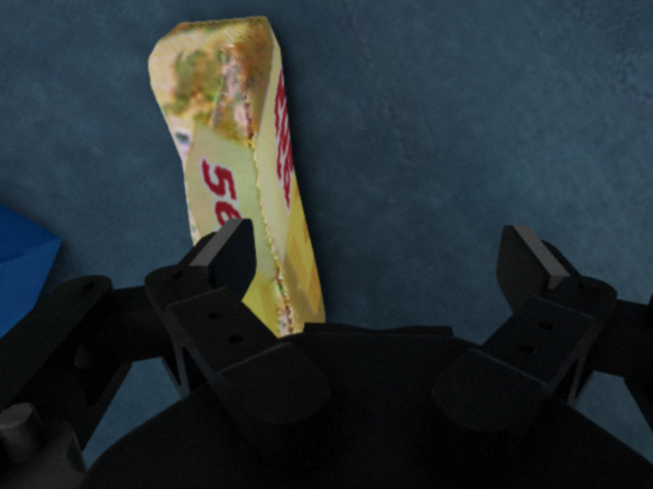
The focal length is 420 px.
<question>Guess how far the surface at (334, 176) is from the lens. Tell me briefly.</question>
<answer>249 mm or so.</answer>
<question>When you look at this photo, can you tell me which of the two, the surface at (604, 102) or the surface at (624, 431), is positioned farther away from the camera that took it? Tell me briefly.</question>
<answer>The surface at (624, 431) is farther.</answer>
<question>Can you tell how far the surface at (89, 403) is from the camera? Tell me briefly.</question>
<answer>It's 97 mm away.</answer>
<question>Could you estimate how far the surface at (191, 361) is from the camera? Tell me briefly.</question>
<answer>89 mm or so.</answer>
